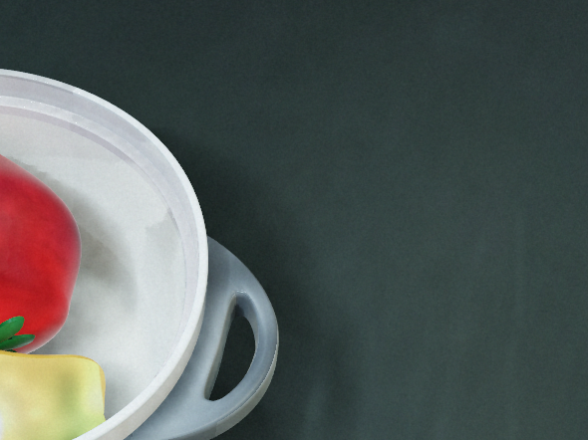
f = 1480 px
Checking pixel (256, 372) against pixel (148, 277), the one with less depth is pixel (256, 372).
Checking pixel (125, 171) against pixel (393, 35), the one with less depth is pixel (125, 171).
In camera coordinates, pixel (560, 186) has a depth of 440 mm.
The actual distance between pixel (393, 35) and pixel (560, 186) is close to 75 mm.
